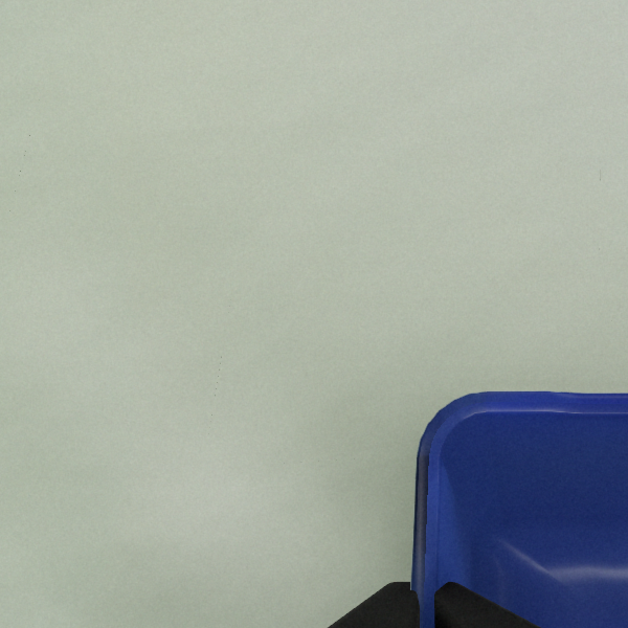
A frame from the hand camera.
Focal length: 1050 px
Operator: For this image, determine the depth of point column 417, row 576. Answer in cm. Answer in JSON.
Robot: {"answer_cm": 10.2}
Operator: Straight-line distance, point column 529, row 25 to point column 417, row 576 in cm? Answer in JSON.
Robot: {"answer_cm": 14.4}
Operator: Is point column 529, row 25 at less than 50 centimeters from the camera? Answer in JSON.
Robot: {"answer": true}
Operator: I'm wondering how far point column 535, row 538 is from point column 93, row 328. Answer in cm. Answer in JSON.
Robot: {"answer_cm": 9.8}
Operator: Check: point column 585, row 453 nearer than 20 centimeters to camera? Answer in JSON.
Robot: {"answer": true}
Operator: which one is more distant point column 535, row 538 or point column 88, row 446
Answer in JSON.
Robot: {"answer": "point column 88, row 446"}
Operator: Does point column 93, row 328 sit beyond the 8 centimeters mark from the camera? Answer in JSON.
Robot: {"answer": true}
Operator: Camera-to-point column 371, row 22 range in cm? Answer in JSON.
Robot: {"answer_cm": 21.6}
